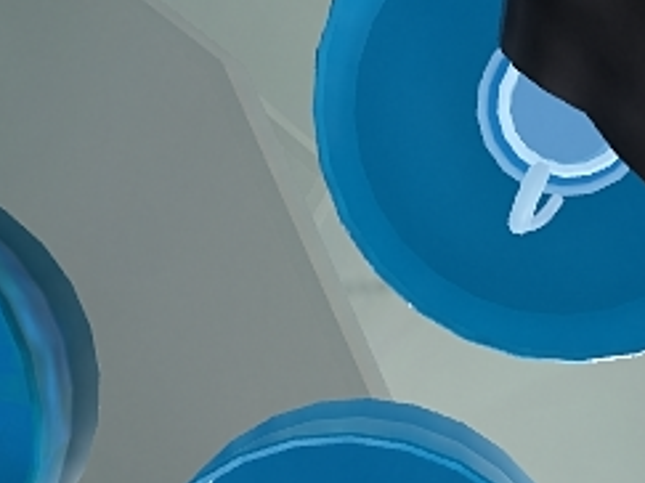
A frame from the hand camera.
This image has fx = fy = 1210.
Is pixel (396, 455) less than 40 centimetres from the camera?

Yes

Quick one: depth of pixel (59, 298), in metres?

Around 0.15 metres

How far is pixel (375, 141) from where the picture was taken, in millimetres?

Around 154 millimetres

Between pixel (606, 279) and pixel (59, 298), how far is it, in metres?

Around 0.07 metres

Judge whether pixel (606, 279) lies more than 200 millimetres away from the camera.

No

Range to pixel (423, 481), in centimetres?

Around 16 centimetres

